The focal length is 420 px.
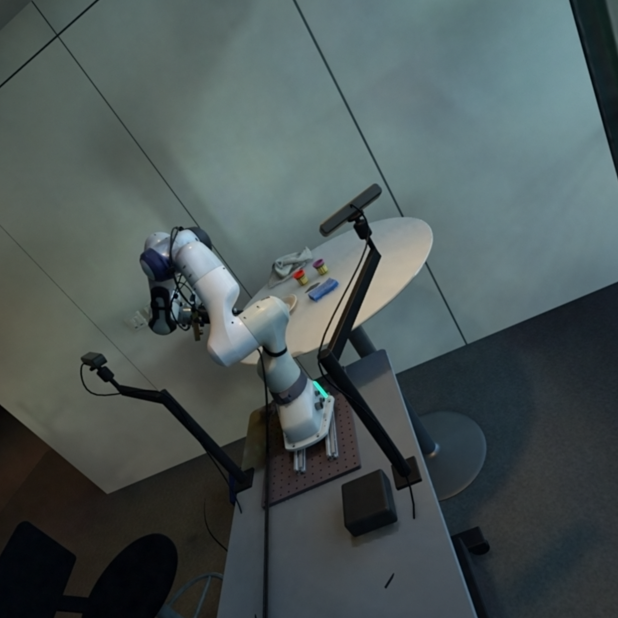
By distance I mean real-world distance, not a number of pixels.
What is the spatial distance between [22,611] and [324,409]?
1.231 meters

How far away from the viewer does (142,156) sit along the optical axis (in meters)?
2.155

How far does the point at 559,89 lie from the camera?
1.908 m

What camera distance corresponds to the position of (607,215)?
2172 mm

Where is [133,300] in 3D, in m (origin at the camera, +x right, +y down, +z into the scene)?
(-1.072, -0.049, 2.581)

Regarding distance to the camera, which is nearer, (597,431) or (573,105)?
(597,431)

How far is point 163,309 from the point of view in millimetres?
1450

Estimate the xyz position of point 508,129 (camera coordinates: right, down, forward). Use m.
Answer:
(0.951, -0.855, 2.000)

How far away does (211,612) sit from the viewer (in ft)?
6.823

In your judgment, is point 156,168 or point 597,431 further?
point 156,168

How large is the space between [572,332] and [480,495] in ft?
3.420

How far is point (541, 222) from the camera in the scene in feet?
7.247

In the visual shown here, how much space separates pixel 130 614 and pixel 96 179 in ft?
6.418

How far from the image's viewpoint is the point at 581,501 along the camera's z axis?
1586 millimetres

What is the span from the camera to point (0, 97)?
6.739 feet

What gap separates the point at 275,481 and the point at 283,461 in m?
0.067
